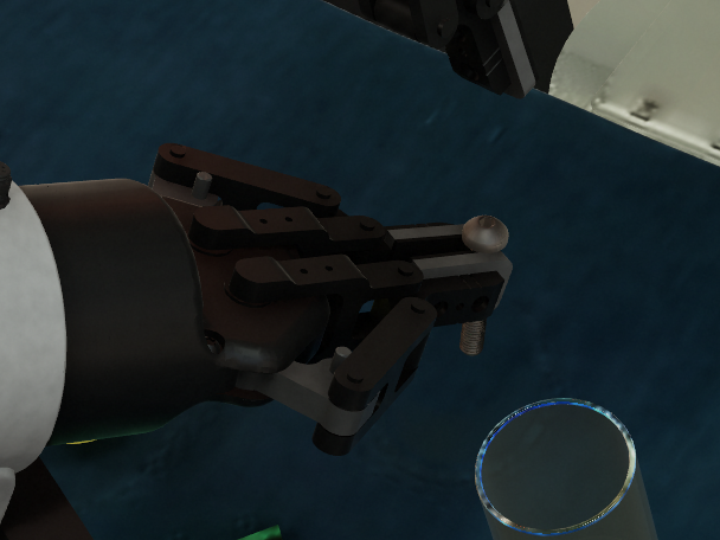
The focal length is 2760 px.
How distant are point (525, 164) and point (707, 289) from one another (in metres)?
0.10

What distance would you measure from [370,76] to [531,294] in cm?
14.5

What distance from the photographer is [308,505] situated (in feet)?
3.48

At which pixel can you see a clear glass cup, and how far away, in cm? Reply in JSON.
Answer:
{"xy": [578, 519], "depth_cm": 99.8}

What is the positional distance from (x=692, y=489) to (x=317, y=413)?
268mm

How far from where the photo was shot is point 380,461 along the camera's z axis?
1.06 m

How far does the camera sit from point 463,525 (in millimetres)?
1038

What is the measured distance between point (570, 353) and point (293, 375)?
29.5 centimetres

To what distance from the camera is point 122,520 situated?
1075mm

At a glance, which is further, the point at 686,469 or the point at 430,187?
the point at 430,187

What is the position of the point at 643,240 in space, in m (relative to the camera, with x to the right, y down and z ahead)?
(0.113, -0.012, 1.101)

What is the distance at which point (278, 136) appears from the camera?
1179 millimetres

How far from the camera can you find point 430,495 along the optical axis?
1050mm

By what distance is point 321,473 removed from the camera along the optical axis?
1.07 metres

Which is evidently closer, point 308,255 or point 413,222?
point 308,255

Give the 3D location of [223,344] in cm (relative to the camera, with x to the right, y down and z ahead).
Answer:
(-3.9, 2.1, 79.2)

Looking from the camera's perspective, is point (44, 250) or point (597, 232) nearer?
point (44, 250)

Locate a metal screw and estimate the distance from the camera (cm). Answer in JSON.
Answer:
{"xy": [492, 230], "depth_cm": 86.7}

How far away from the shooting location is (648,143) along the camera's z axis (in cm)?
113.1
